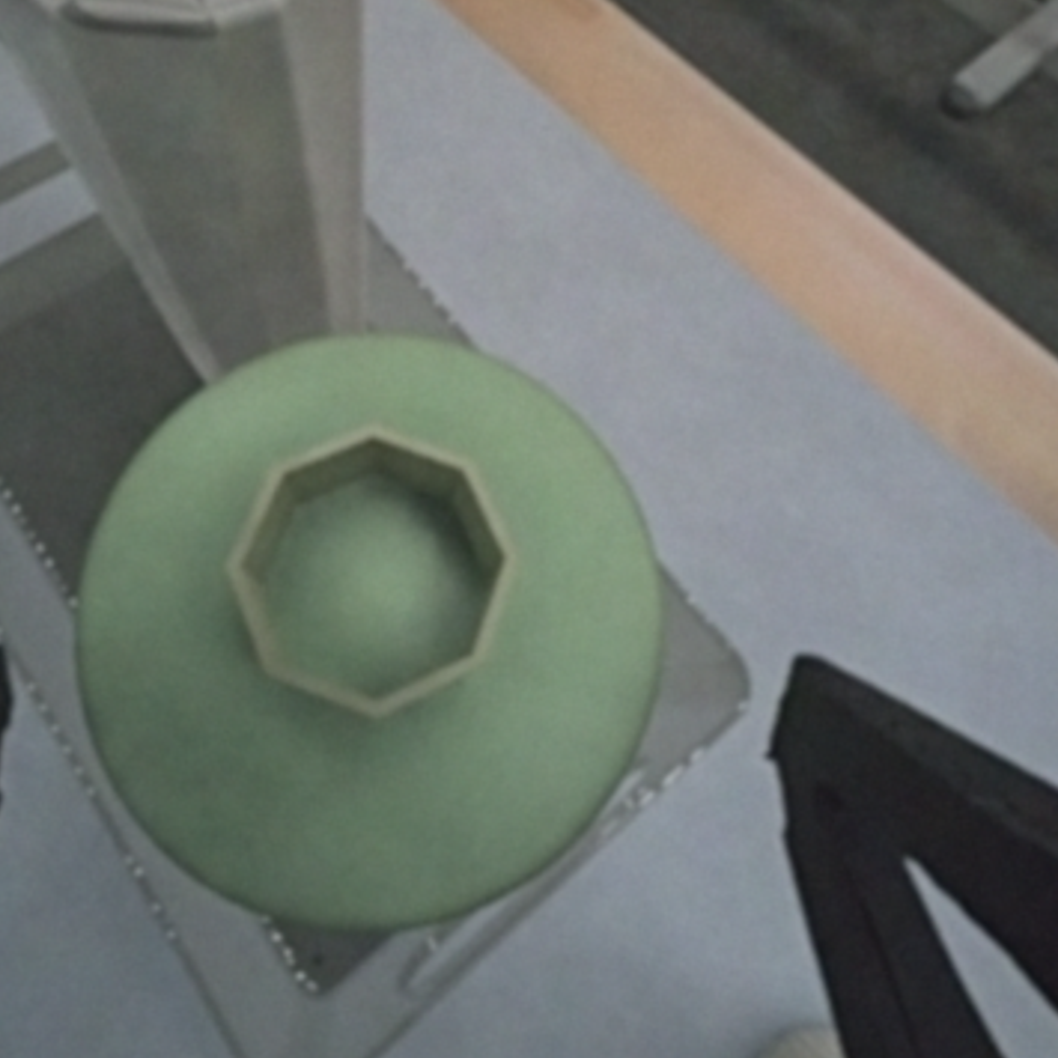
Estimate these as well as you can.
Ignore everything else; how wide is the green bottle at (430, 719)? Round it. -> about 8 centimetres
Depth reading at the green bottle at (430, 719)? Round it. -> about 10 centimetres
